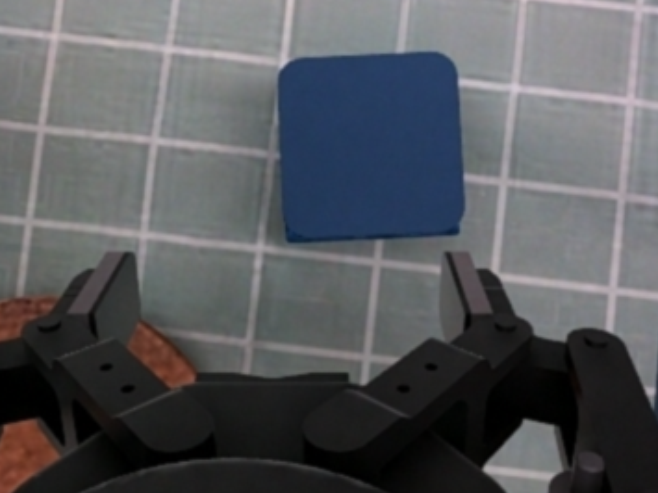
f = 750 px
- How much distance separates the camera from the spot at pixel 456,141 in cm?
- Approximately 25.0 cm.
- What's the camera's distance to the blue box @ 360,136 in cm?
- It's roughly 25.1 cm from the lens.
- How much distance lies between the blue box @ 360,136 and the spot at pixel 343,199, point to point in cm?
- The distance is about 2.2 cm.
